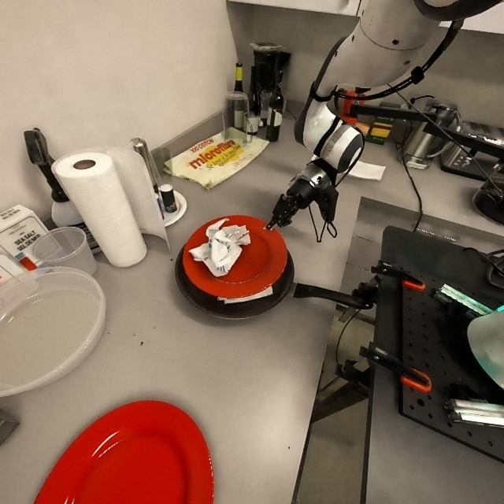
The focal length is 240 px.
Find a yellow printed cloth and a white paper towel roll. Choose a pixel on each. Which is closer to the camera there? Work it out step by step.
Yellow printed cloth: at (205, 169), depth ≈ 102.1 cm
White paper towel roll: at (131, 205), depth ≈ 67.5 cm
Comparison: 67.5 < 102.1
Closer: white paper towel roll
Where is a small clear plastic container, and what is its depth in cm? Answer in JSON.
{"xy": [66, 240], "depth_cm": 62.2}
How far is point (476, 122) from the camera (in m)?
1.161
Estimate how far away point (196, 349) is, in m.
0.532
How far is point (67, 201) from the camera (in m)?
0.585
